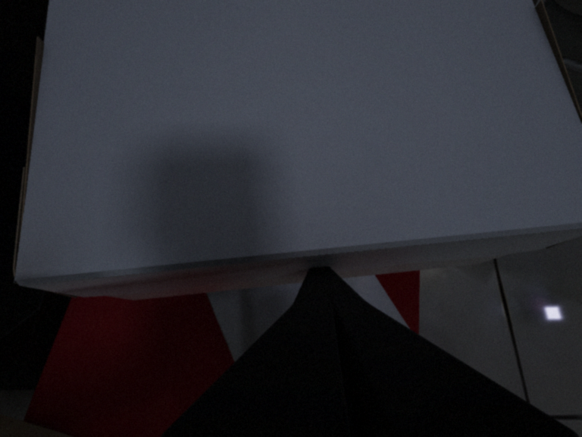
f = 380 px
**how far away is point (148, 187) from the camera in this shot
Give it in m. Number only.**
0.09

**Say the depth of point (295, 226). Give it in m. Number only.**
0.09

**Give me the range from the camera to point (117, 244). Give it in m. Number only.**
0.09

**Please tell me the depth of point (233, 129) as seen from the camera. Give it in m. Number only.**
0.10

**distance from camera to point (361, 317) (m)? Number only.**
0.07

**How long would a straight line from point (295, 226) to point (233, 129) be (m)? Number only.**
0.03

